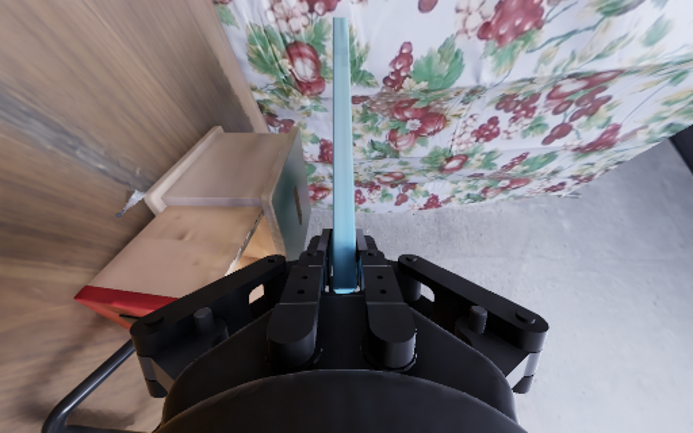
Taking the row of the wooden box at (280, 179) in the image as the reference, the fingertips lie below it.
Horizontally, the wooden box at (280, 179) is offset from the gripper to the left.
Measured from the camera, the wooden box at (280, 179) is 22.5 centimeters away.
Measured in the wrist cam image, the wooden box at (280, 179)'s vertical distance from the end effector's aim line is 3.3 centimeters up.
